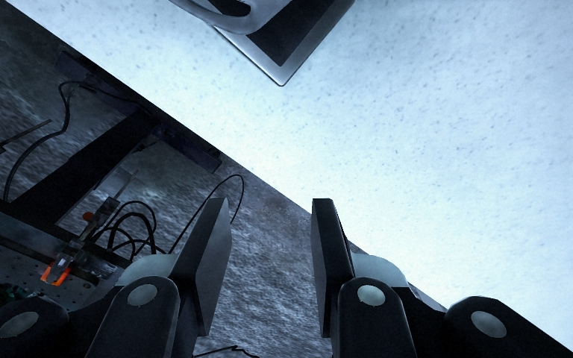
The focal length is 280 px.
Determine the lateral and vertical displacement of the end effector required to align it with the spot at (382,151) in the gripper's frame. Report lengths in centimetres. Move 8.4 centimetres to the right and 2.0 centimetres down.
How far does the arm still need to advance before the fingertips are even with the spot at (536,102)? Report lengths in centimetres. Around 13.6 centimetres to go.
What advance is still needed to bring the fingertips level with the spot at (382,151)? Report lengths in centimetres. 13.2 centimetres in the pointing direction.
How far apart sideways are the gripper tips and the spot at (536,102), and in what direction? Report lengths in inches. 7.8 inches to the right or so.
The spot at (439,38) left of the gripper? no
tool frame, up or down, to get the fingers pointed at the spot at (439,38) Shift up.
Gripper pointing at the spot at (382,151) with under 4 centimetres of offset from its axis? no
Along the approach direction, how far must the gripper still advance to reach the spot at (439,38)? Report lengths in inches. I'd say 5.0 inches.
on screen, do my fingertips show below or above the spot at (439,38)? The fingertips appear below the spot at (439,38) in the photo.
